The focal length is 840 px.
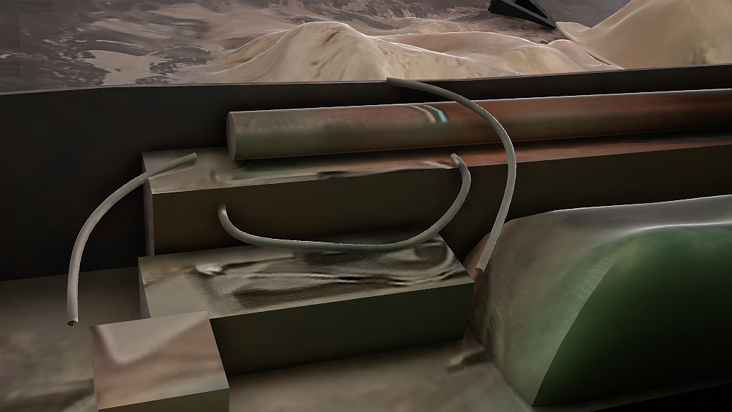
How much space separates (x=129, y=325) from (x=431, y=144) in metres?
0.19

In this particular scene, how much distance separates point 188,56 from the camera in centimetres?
79.9

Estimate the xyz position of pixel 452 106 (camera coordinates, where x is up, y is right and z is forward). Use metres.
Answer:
(0.055, 0.049, 0.472)

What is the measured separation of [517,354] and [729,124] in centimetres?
23.5

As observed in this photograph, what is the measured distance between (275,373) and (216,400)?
0.07m

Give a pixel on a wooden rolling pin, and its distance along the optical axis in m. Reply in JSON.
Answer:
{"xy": [413, 130], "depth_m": 0.460}

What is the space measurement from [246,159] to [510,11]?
0.60 metres

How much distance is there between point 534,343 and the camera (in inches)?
16.20

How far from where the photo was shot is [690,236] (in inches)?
16.52

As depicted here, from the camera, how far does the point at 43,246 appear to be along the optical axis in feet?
1.48

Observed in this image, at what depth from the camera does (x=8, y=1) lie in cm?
87.8

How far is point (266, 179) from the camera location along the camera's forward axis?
429 mm

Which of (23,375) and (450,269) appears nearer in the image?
(23,375)

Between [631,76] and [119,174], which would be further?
[631,76]

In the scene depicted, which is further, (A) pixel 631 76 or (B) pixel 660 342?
(A) pixel 631 76

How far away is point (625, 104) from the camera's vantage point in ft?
1.66

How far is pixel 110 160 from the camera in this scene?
438mm

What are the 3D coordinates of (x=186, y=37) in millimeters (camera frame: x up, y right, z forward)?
(168, -179, 840)
